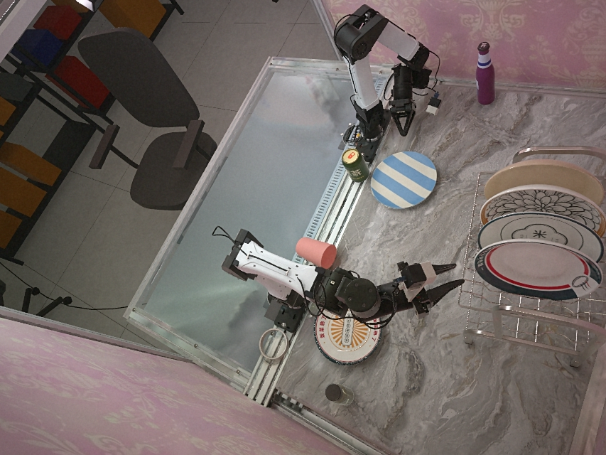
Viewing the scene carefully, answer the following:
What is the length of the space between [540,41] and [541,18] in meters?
0.08

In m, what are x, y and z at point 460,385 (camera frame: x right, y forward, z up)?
(0.389, 1.067, -0.390)

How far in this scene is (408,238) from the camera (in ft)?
4.20

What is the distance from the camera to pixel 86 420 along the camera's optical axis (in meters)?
0.56

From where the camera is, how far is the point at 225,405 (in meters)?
1.03

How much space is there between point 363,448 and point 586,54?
1.24m

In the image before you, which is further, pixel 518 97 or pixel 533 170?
pixel 518 97

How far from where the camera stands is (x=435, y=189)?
1.31m

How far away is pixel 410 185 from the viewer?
4.386 feet

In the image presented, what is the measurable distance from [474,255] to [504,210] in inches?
14.21

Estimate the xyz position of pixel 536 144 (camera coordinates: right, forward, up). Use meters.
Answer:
(0.669, 1.245, 0.237)

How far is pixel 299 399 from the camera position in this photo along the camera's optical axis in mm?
1206

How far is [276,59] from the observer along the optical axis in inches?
73.44

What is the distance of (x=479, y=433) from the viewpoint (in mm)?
1012

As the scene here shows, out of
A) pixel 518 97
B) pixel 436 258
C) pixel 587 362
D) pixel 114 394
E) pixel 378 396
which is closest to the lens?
pixel 114 394

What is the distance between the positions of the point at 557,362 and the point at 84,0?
47.80 inches

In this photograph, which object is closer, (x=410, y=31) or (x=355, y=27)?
(x=355, y=27)
